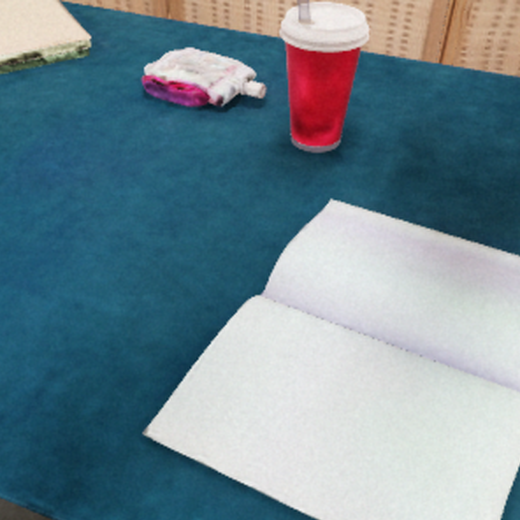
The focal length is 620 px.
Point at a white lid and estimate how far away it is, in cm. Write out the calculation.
Position in the image: (350, 34)
Endpoints: (281, 27), (368, 27)
Apparent size = 368 - 281 = 87 px
Actual size ≈ 7.8 cm
Distance from the camera = focal length × actual size / apparent size = 620 × 7.8 / 87 = 55.6 cm
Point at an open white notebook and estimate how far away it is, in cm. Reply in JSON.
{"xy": [406, 364], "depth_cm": 40.8}
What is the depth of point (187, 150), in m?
0.631
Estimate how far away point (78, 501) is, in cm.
35.3
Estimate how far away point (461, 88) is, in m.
0.740
